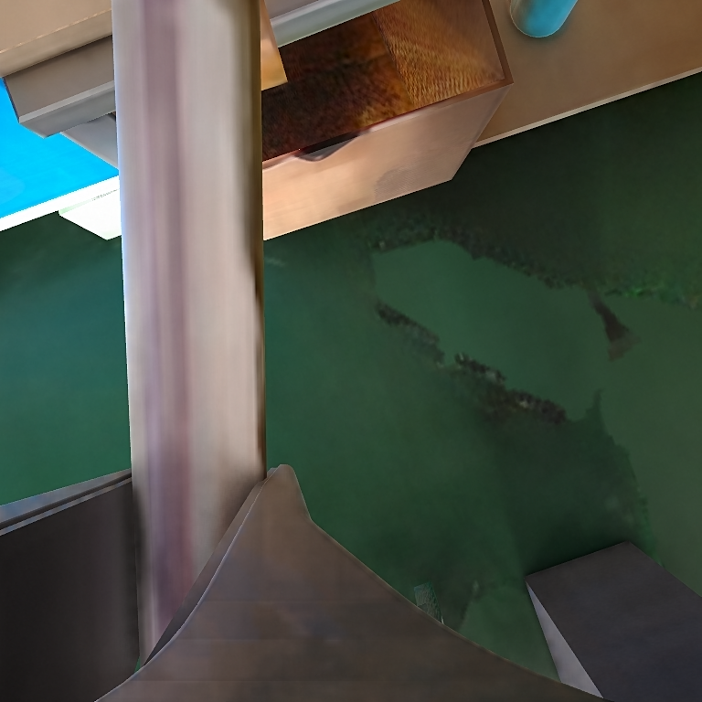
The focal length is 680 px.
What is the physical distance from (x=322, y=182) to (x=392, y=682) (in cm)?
58.0

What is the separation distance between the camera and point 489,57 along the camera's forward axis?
484 mm

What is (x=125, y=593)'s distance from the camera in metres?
0.08

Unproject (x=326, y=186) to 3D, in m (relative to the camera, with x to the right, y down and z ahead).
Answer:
(-0.022, -0.146, 0.604)

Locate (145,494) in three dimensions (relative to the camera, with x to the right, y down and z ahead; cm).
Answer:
(-2.4, 1.6, 7.8)

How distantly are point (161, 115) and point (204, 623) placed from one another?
0.06 meters

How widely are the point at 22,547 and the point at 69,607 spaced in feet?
0.04

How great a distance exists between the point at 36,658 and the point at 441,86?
2.101 ft

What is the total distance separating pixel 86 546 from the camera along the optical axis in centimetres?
6.9

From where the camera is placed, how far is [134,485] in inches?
3.16

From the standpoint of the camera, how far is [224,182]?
73 mm

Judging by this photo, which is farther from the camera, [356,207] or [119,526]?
[356,207]

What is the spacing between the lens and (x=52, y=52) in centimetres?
33.1

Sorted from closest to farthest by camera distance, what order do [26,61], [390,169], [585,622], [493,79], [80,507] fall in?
[80,507], [26,61], [493,79], [390,169], [585,622]

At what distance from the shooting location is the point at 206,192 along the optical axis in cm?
7.2

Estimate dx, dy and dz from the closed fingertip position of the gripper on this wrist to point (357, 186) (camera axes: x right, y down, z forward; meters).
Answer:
(0.026, -0.177, 0.549)

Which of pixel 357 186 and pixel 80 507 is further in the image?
pixel 357 186

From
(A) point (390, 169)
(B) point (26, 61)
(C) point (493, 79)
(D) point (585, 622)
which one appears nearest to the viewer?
(B) point (26, 61)

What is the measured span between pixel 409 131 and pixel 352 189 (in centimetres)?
15.2

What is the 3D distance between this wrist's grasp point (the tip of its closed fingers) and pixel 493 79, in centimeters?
46.8

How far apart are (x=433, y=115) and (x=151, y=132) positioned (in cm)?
44.8

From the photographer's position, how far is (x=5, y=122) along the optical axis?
53.1 centimetres

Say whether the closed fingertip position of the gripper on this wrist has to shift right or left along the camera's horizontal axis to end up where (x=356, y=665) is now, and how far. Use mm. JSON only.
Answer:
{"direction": "right", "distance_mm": 20}

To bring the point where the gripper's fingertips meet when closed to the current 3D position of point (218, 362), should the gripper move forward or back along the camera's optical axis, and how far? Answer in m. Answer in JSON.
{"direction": "back", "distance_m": 0.024}

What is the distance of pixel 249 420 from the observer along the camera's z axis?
0.259 ft

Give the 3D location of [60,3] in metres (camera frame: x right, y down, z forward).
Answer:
(-0.135, -0.161, 0.314)

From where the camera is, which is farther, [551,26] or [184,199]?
[551,26]
